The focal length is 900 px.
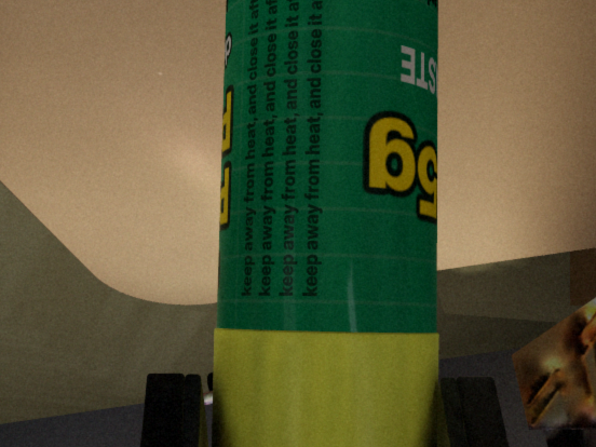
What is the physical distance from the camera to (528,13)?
1.203 ft

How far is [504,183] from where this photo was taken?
46.7 centimetres

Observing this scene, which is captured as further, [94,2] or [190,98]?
[190,98]

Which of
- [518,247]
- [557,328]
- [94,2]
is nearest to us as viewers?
[94,2]

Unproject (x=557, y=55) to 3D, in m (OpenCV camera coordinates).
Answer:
(0.112, -0.072, 0.387)

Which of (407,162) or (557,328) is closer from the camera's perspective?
(407,162)

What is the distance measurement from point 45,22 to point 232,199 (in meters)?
0.284

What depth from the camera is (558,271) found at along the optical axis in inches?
78.97

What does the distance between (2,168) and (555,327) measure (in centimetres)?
149.5

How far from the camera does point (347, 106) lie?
109 mm

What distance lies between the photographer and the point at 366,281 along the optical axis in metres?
0.108

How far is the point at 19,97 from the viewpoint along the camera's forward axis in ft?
1.344

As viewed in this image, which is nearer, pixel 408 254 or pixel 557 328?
pixel 408 254

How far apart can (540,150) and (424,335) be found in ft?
1.151

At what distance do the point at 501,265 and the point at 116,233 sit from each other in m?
1.577

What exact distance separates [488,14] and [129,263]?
0.270 meters

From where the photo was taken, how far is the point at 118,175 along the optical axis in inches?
18.13

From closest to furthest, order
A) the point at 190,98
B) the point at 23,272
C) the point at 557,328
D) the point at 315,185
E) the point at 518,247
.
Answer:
1. the point at 315,185
2. the point at 190,98
3. the point at 518,247
4. the point at 557,328
5. the point at 23,272

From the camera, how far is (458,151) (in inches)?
17.49

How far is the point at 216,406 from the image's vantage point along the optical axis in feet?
0.377

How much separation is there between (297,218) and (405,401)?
0.084 feet

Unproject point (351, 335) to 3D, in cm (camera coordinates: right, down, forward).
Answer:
(0.6, 1.3, 10.6)

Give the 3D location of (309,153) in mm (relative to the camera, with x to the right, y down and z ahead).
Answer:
(1, -8, 109)
